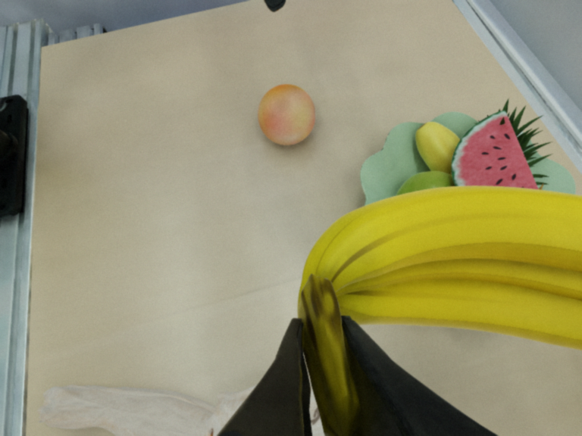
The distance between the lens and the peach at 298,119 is 379 mm.
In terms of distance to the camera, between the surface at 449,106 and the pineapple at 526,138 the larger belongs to the surface at 449,106.
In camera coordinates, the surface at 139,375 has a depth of 330 mm.
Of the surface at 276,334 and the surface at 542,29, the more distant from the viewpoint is the surface at 542,29.
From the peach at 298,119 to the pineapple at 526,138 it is 244 mm.
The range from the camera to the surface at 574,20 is 430 mm.
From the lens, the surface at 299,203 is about 402 mm away.
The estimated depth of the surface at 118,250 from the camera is 385 mm.
